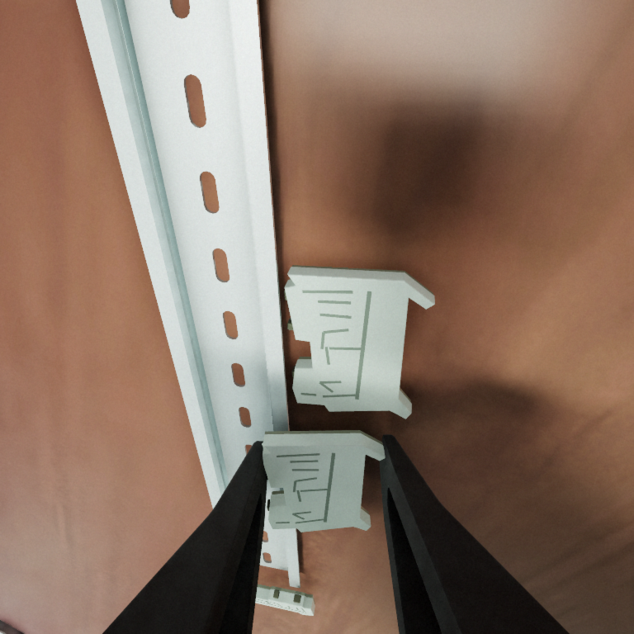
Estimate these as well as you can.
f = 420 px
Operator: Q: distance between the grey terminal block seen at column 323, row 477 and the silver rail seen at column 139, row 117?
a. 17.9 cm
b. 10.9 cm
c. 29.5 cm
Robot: b
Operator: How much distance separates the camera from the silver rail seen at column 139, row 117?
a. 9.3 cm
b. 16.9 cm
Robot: a
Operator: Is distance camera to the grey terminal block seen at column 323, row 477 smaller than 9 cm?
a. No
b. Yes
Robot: a
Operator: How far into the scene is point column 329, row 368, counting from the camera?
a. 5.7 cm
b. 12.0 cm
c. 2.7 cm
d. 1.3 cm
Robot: b
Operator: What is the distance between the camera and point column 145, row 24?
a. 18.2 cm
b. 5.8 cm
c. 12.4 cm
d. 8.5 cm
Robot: d
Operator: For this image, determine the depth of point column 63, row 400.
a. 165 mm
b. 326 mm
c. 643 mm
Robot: a
